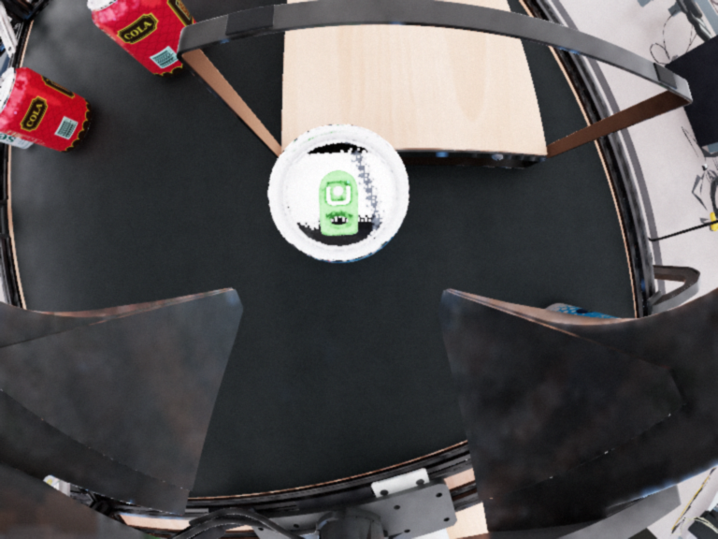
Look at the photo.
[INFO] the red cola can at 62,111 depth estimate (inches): 7
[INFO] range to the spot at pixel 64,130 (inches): 8
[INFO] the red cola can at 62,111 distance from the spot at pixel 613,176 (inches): 22
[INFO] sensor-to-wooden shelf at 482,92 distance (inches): 8
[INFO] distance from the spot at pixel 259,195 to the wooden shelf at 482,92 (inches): 8
